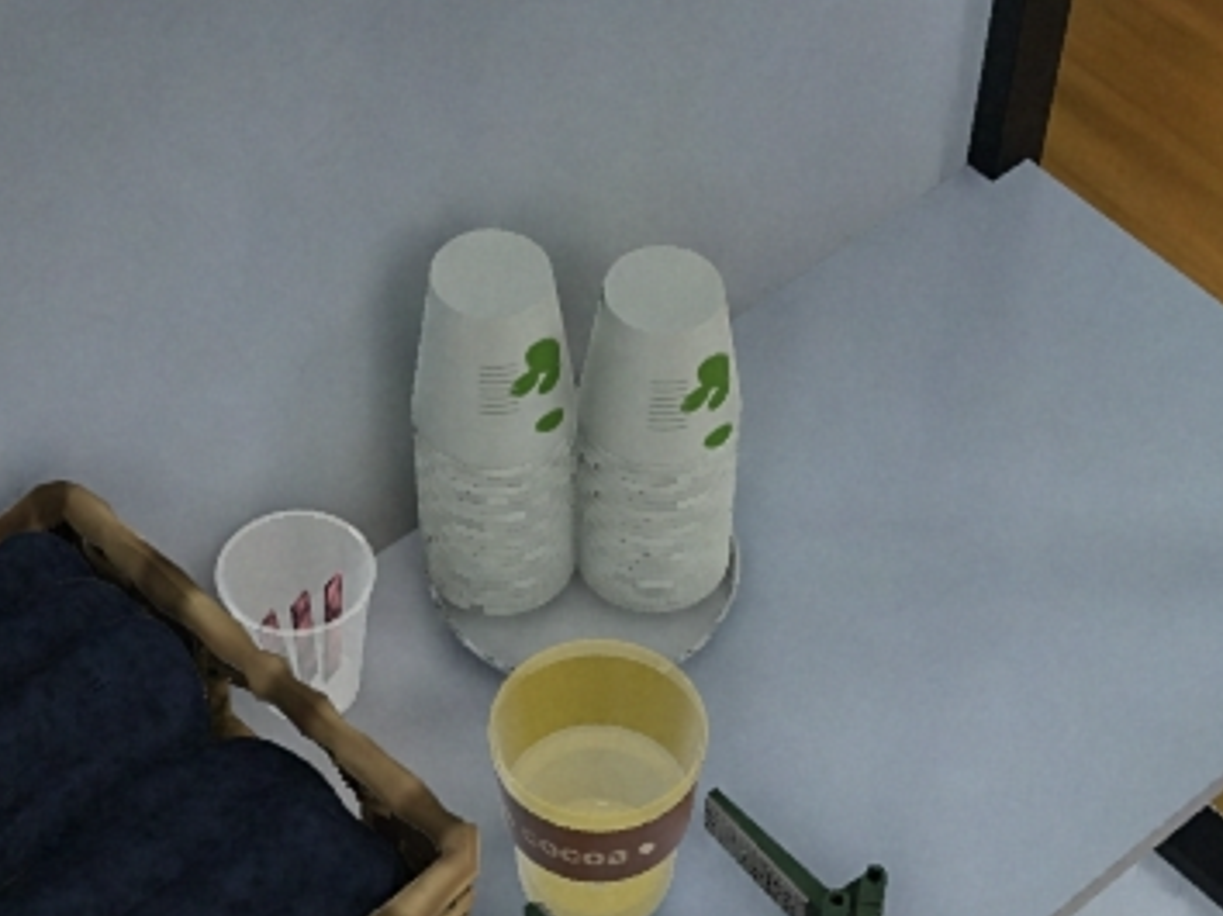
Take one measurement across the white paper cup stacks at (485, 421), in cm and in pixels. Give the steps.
Physical span ≈ 7.1 cm
Edge pixels: (411, 421), (576, 421)
Span in pixels = 576 - 411 = 165 px
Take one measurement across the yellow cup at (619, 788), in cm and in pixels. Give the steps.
Physical span ≈ 7.9 cm
Edge pixels: (497, 788), (697, 788)
Span in pixels = 697 - 497 = 200 px
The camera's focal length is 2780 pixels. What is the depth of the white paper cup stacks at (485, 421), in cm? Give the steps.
Depth = focal length · physical span / span in pixels = 2780 · 7.1 / 165 = 119.6 cm
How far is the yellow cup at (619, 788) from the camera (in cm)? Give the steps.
Depth = focal length · physical span / span in pixels = 2780 · 7.9 / 200 = 109.8 cm
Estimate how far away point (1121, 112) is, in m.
2.921
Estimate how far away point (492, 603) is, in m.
1.268
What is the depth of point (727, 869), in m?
1.212
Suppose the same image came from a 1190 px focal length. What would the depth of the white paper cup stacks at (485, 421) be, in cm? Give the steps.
Depth = focal length · physical span / span in pixels = 1190 · 7.1 / 165 = 51.2 cm
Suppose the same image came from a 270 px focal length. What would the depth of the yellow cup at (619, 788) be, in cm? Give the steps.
Depth = focal length · physical span / span in pixels = 270 · 7.9 / 200 = 10.7 cm
